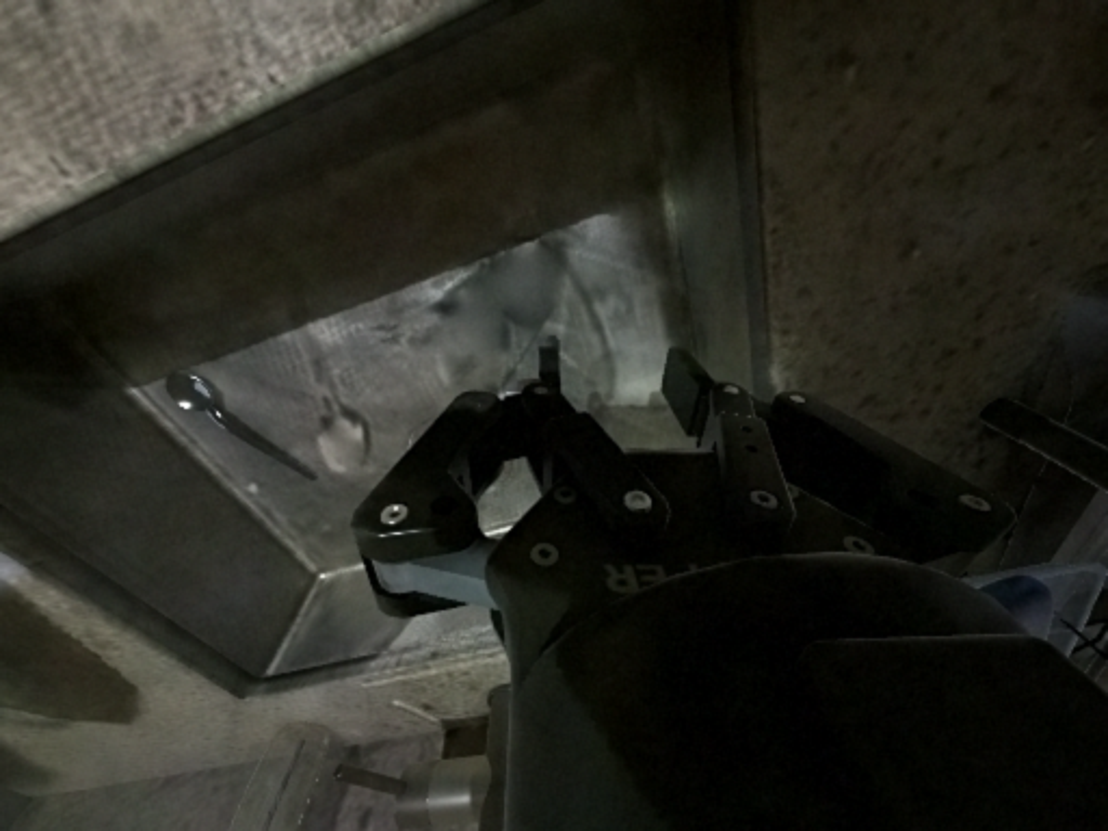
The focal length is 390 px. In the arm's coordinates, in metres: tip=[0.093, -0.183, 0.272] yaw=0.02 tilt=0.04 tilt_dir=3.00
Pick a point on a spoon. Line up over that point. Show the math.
Spoon: pixel (180, 384)
Where the gripper would land: (579, 274)
Error right in the picture ≈ -0.374 m
Error up in the picture ≈ -0.108 m
Picture right, in the arm's axes = (cos(yaw), sin(yaw)) = (cos(0.02), sin(0.02)) = (1.000, 0.020)
Picture up, in the arm's axes = (-sin(yaw), cos(yaw)) = (-0.020, 1.000)
Move = error right × picture right + error up × picture up = -0.374 × (1.000, 0.020) + (-0.108) × (-0.020, 1.000) = (-0.372, -0.115) m
Target = tip + move = (0.093, -0.183) + (-0.372, -0.115) = (-0.279, -0.298) m
Length of the move = √((-0.372)² + (-0.115)²) = 0.389 m
Lined up already (within 0.02 m)? 0.389 ≥ 0.02, so no
